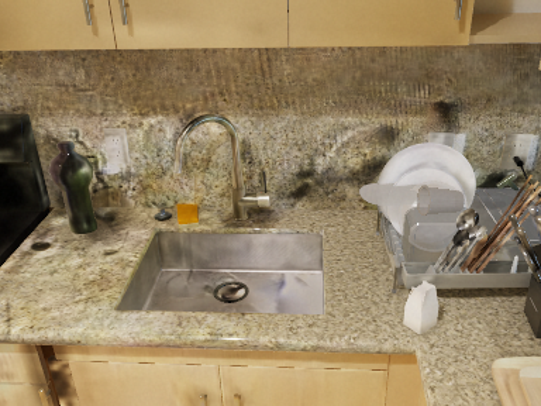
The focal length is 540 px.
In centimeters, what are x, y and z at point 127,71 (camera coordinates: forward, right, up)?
(157.2, -41.4, 38.1)

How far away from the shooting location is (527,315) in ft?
4.06

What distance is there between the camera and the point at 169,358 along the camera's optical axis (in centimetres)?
129.7

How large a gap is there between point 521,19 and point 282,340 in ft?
3.25

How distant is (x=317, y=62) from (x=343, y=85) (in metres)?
0.10

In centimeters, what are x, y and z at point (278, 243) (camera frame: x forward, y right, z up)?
(165.7, 2.4, -12.3)

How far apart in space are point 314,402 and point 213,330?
1.058 ft

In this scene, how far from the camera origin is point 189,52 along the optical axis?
1533mm

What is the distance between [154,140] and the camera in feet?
5.47

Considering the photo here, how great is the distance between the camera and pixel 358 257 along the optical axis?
4.878ft

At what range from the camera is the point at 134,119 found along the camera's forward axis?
164.0 cm

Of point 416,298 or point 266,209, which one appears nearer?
point 416,298

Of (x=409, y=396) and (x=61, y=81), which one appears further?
(x=61, y=81)

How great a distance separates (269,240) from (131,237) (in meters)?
0.41

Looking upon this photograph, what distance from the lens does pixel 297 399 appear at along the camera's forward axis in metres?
1.33

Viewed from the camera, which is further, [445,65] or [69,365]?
[445,65]

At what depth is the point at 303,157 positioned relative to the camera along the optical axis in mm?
1655
